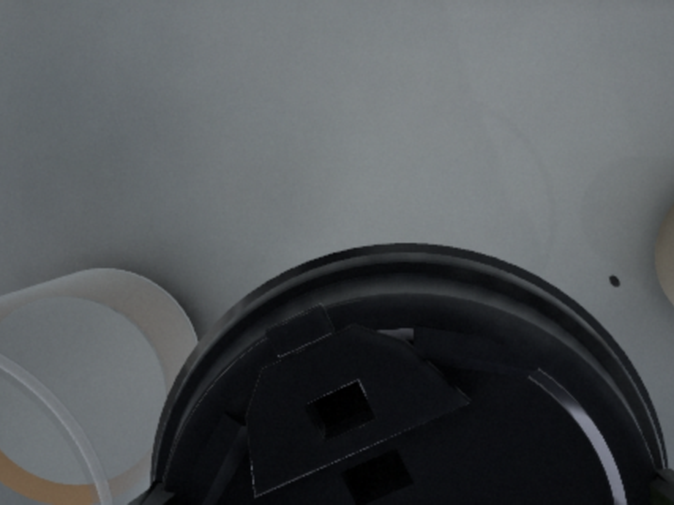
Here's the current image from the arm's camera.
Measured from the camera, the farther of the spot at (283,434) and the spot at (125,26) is the spot at (125,26).
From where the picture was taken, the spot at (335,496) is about 5.5 inches away.
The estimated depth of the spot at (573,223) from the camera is 11.9 inches.
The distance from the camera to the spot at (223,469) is 5.4 inches.
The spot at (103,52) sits 12.0 inches from the camera.
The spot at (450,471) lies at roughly 5.4 inches from the camera.
